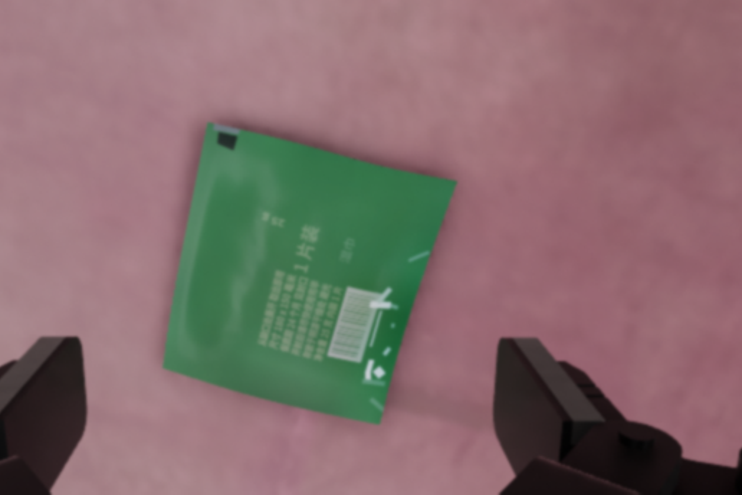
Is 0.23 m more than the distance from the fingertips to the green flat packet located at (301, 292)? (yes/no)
Yes.

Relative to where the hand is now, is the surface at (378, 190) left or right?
Right.

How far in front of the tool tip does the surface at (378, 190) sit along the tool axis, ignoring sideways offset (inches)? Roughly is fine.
About 4 in.

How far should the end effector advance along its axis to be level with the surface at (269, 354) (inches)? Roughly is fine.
About 4 in.

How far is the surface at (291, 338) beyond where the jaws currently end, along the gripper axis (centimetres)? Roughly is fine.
About 9 cm.

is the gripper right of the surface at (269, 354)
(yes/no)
Yes.

